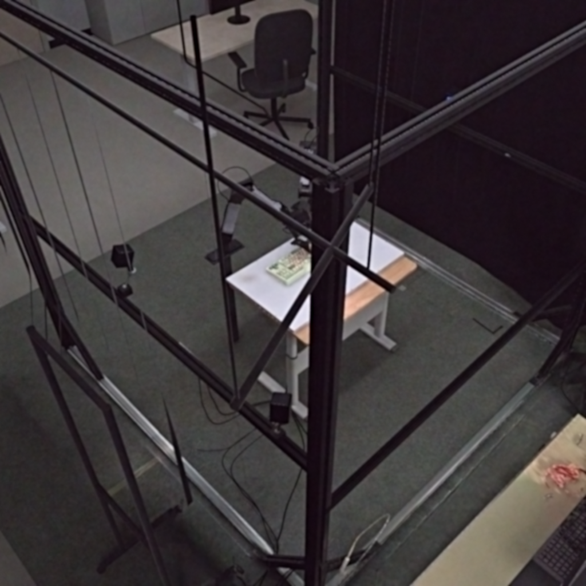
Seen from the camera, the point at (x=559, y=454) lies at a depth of 2.57 meters.
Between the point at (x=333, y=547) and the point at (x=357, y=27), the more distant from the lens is the point at (x=357, y=27).
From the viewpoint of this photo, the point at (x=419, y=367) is 3.85 meters away.
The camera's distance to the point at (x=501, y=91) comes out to 1.70 meters.
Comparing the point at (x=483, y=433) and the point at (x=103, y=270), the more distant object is the point at (x=103, y=270).
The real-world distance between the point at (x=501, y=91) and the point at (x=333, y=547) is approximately 2.21 meters.
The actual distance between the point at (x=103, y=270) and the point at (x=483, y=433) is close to 2.63 meters.
